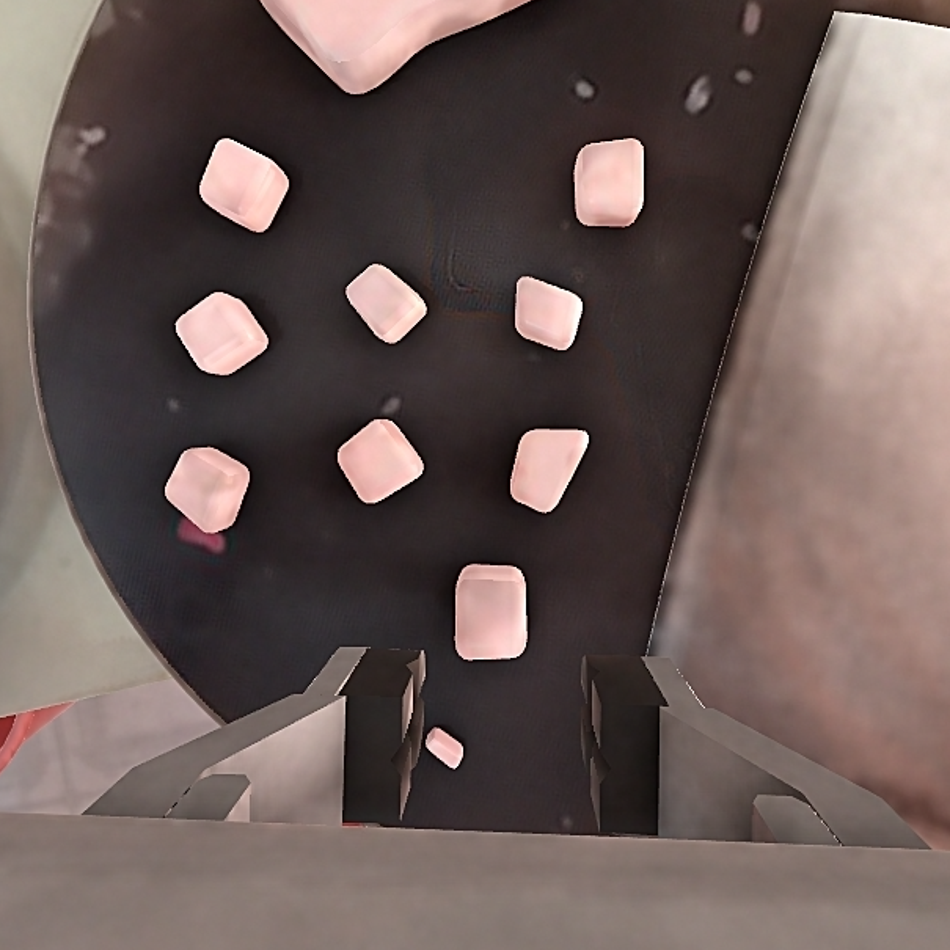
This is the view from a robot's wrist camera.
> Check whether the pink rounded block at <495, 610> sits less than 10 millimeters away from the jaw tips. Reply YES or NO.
NO
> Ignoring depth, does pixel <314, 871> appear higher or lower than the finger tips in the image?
lower
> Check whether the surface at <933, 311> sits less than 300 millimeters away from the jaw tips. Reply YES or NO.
YES
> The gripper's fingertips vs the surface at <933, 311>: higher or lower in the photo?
lower
